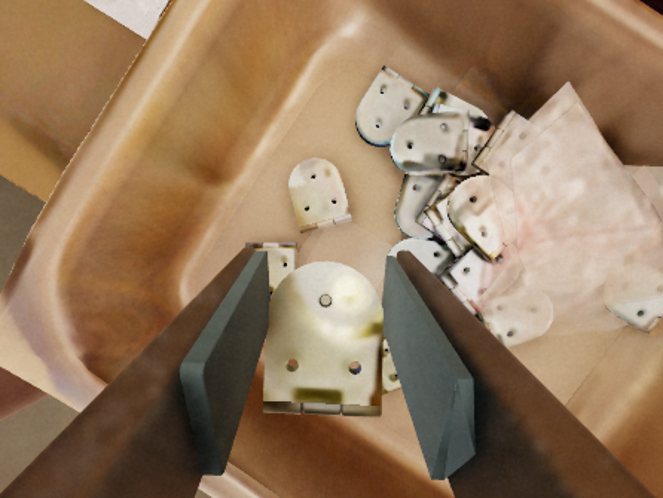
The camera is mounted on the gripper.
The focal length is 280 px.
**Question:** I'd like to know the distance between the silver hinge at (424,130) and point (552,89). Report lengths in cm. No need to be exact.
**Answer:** The real-world distance between the silver hinge at (424,130) and point (552,89) is approximately 6 cm.

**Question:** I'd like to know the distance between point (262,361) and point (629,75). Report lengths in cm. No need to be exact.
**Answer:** The real-world distance between point (262,361) and point (629,75) is approximately 23 cm.

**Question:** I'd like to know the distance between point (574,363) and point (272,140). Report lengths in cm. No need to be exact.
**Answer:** The real-world distance between point (574,363) and point (272,140) is approximately 24 cm.

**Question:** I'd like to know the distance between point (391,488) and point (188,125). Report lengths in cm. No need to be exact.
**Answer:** The real-world distance between point (391,488) and point (188,125) is approximately 22 cm.

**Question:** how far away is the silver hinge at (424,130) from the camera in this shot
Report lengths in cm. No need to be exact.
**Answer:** Relative to the camera, the silver hinge at (424,130) sits at a depth of 16 cm.

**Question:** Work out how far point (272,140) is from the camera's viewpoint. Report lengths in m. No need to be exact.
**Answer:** The range from the camera to point (272,140) is 0.18 m.

